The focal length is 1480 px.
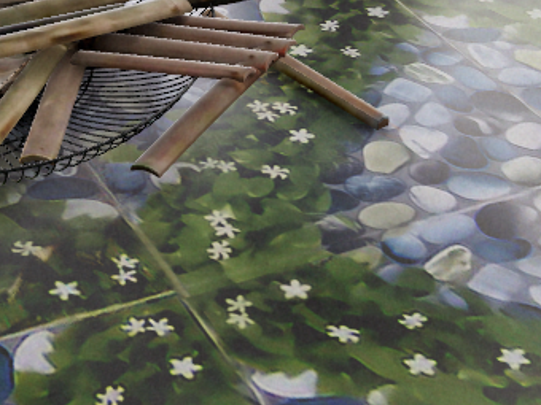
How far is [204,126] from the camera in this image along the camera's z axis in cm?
114.3

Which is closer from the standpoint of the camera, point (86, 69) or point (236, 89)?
point (236, 89)

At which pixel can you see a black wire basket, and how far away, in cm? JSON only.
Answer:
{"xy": [172, 102], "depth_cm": 117.3}

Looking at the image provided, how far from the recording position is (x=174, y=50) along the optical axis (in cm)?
124.8

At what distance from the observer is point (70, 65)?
127.6 centimetres

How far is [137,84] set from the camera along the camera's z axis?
1.270 meters

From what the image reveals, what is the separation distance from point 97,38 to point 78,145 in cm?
14.3

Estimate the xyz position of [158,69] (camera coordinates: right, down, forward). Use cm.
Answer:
(-9.3, -11.1, 122.6)

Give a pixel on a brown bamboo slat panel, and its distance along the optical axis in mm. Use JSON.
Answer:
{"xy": [249, 56], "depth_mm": 1208}

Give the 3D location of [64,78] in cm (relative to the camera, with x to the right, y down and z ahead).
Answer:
(-17.5, -10.5, 125.6)

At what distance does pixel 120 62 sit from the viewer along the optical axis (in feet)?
4.096

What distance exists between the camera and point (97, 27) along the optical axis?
1.256 meters

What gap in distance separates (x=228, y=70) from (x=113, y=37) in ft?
0.481

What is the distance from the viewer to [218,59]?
1221mm

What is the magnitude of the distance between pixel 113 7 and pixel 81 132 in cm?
15.6

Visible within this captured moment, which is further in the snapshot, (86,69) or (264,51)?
(86,69)

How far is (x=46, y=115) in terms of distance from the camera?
120.1 centimetres

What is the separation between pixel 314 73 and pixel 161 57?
168 mm
